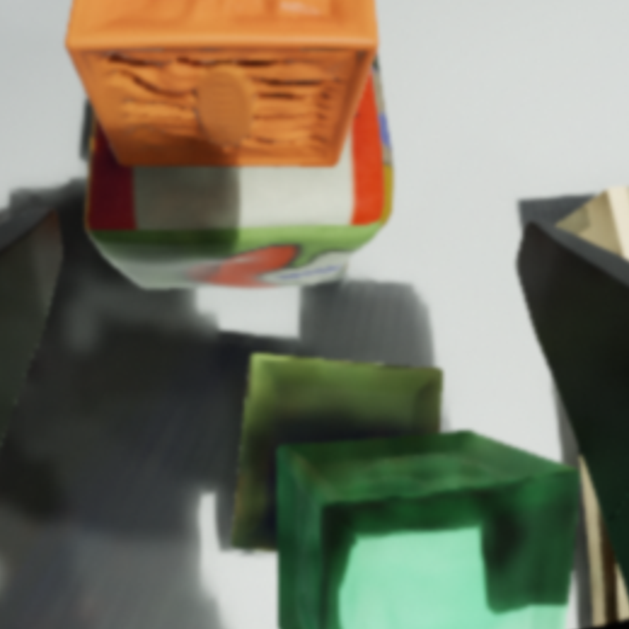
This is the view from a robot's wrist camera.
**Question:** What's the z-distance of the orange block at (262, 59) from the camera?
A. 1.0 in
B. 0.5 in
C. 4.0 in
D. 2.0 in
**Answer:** C. 4.0 in

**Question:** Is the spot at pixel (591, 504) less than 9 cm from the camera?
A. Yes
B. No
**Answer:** B. No

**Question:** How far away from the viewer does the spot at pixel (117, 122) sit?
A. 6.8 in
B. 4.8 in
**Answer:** B. 4.8 in

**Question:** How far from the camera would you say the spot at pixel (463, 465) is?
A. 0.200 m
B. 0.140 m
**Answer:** B. 0.140 m

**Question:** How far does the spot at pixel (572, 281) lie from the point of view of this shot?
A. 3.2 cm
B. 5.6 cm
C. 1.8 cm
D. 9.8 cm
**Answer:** D. 9.8 cm

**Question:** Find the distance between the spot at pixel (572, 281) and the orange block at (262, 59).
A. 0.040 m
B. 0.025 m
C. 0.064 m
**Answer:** C. 0.064 m

